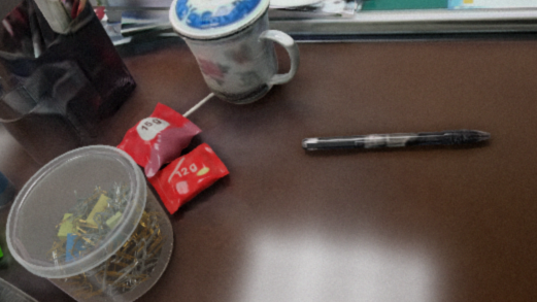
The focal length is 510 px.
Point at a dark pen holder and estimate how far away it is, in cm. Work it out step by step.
Pixel: (90, 96)
Opposite edges: (12, 9), (86, 137)
Size in the image = √((86 − 12)² + (137 − 9)²) = 148 px
True size ≈ 13.9 cm
Depth = focal length × true size ÷ size in the image = 510 × 13.9 ÷ 148 = 47.9 cm
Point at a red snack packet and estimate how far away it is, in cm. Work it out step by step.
Pixel: (205, 173)
Opposite edges: (159, 195), (217, 157)
Size in the image = √((217 − 159)² + (195 − 157)²) = 69 px
True size ≈ 5.7 cm
Depth = focal length × true size ÷ size in the image = 510 × 5.7 ÷ 69 = 42.1 cm
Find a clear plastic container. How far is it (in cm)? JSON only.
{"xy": [93, 179], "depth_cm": 36.0}
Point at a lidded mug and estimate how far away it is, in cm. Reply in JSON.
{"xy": [223, 1], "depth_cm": 40.7}
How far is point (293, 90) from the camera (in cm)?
48.1
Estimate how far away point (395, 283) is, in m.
0.342
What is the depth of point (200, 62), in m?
0.443
